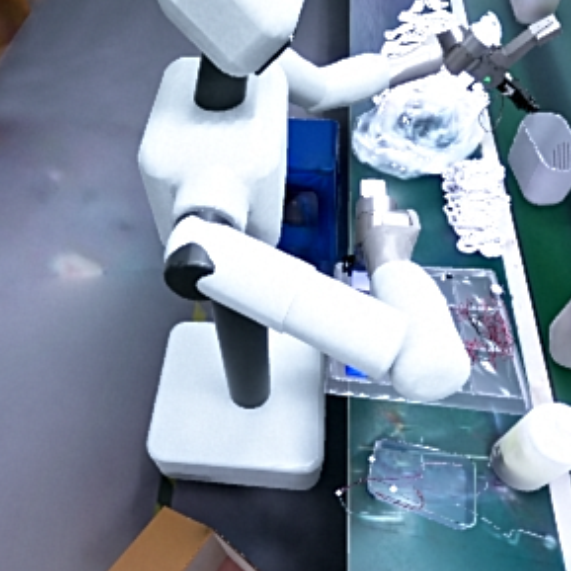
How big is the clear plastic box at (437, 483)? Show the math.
True size ≈ 19.1 cm
Edge pixels: (369, 458), (475, 498)
Size in the image = √((475 − 369)² + (498 − 458)²) = 113 px
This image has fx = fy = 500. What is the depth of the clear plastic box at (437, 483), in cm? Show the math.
Depth = focal length × true size ÷ size in the image = 500 × 19.1 ÷ 113 = 84.5 cm
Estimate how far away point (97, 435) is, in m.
1.767
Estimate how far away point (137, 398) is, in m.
1.834
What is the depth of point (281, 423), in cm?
146.9
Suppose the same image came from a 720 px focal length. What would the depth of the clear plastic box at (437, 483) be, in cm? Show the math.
Depth = focal length × true size ÷ size in the image = 720 × 19.1 ÷ 113 = 121.7 cm
